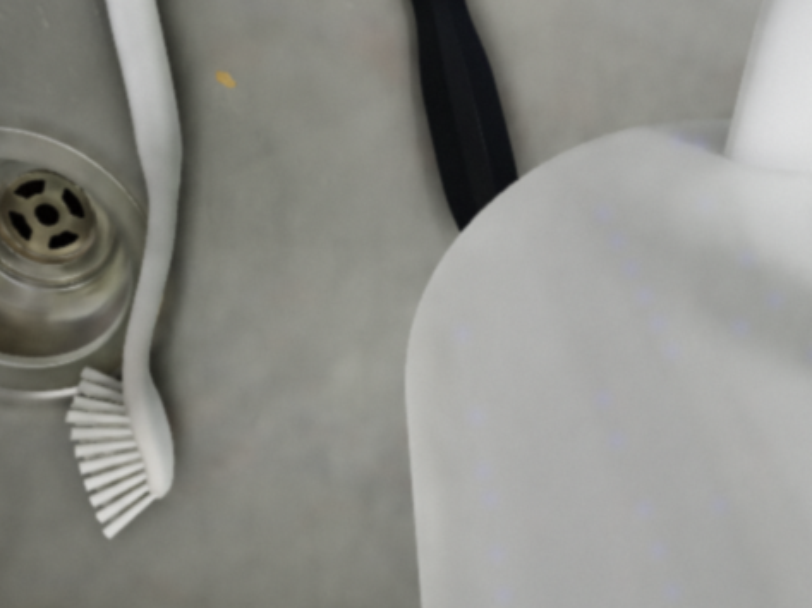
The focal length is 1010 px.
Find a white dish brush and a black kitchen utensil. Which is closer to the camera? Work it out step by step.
White dish brush: pixel (126, 430), depth ≈ 39.0 cm
Black kitchen utensil: pixel (452, 114), depth ≈ 33.6 cm
Comparison: 33.6 < 39.0
Closer to the camera: black kitchen utensil
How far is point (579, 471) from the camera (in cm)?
9.4
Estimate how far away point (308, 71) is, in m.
0.341
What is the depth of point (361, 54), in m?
0.338
